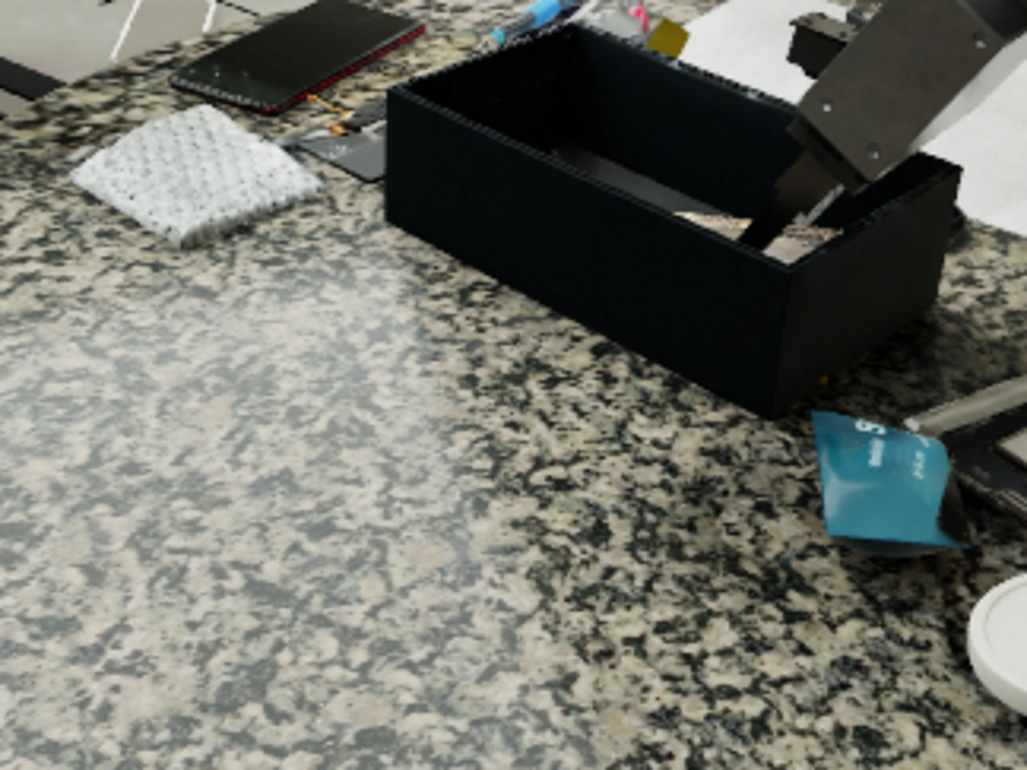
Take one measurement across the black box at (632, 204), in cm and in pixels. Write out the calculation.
Physical size ≈ 26.3 cm
Edge pixels: (387, 111), (919, 314)
Size in the image = √((919 − 387)² + (314 − 111)²) = 569 px
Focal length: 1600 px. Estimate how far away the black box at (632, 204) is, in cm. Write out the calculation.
Distance = focal length × physical size ÷ size in the image = 1600 × 26.3 ÷ 569 = 74.0 cm
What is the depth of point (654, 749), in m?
0.506
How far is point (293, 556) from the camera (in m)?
0.575
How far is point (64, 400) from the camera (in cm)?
64.7
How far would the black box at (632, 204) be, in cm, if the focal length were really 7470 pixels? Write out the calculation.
Distance = focal length × physical size ÷ size in the image = 7470 × 26.3 ÷ 569 = 345.3 cm
